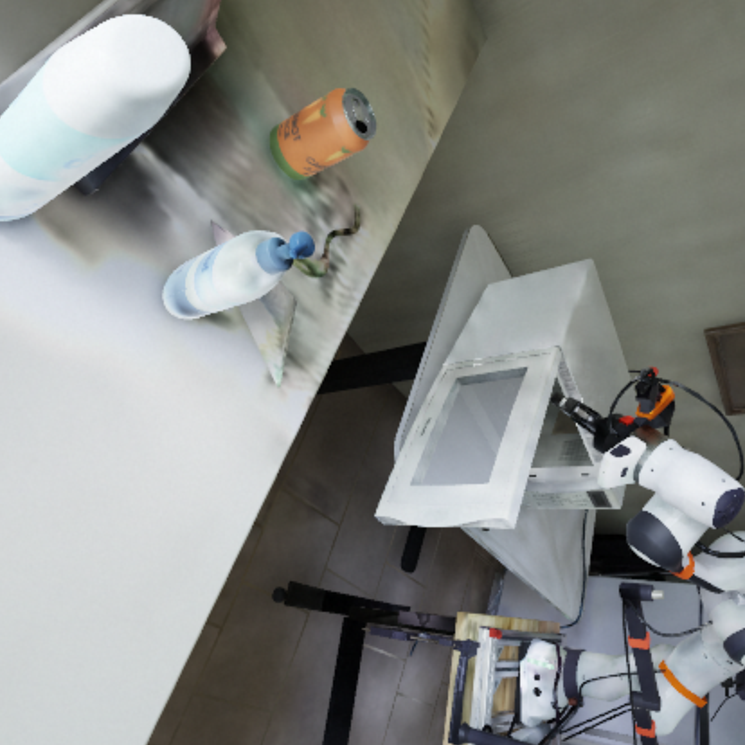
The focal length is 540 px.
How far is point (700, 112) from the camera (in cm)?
116.5
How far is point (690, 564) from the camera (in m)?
0.903
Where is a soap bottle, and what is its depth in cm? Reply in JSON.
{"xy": [261, 269], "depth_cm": 48.9}
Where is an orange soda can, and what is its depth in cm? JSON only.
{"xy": [312, 135], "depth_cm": 62.1}
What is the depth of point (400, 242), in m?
1.693
